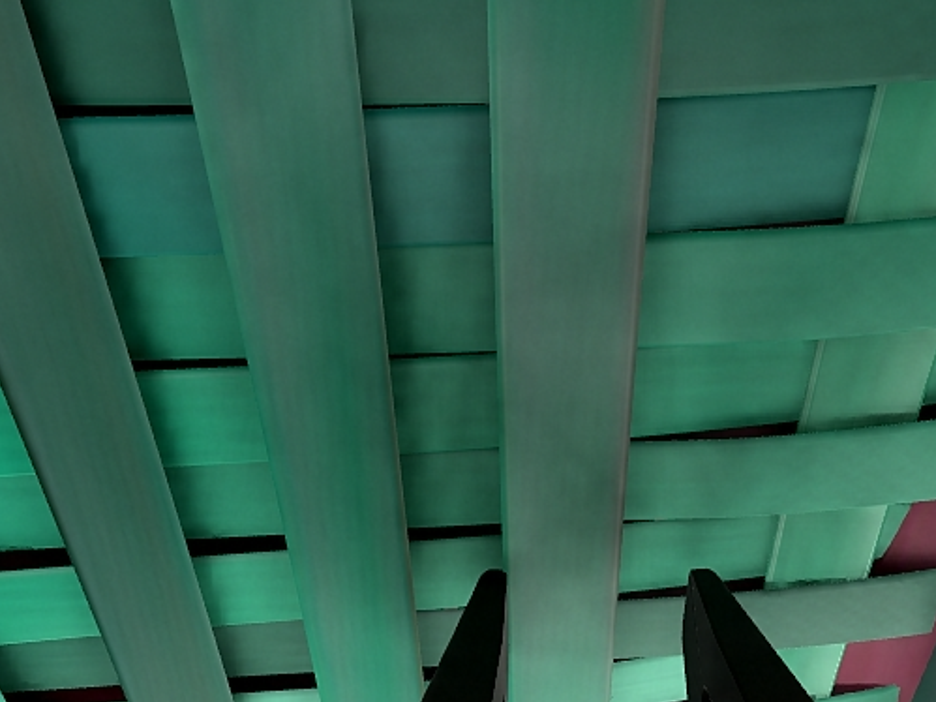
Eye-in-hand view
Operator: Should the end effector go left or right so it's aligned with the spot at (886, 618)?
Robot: Right
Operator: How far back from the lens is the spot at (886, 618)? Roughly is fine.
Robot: 0.14 metres
